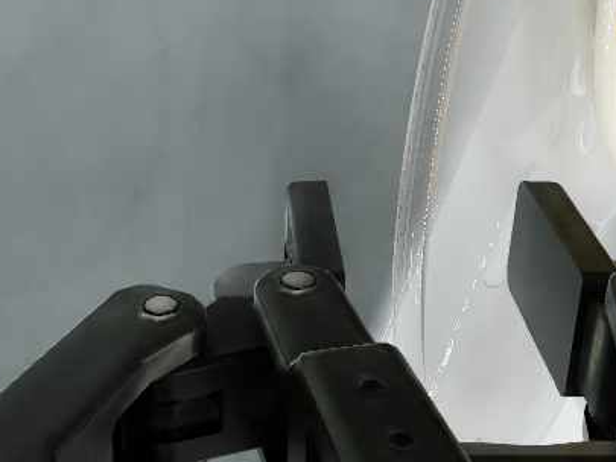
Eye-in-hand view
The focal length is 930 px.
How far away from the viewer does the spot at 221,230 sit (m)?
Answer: That's 0.218 m.
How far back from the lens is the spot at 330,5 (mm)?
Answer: That's 233 mm.
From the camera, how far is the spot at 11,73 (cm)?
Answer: I'd estimate 26.5 cm.
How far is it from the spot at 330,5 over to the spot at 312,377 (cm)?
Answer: Somewhere around 15.3 cm.
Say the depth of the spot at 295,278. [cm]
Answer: It's roughly 12.3 cm from the lens.
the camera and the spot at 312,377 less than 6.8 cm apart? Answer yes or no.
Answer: no
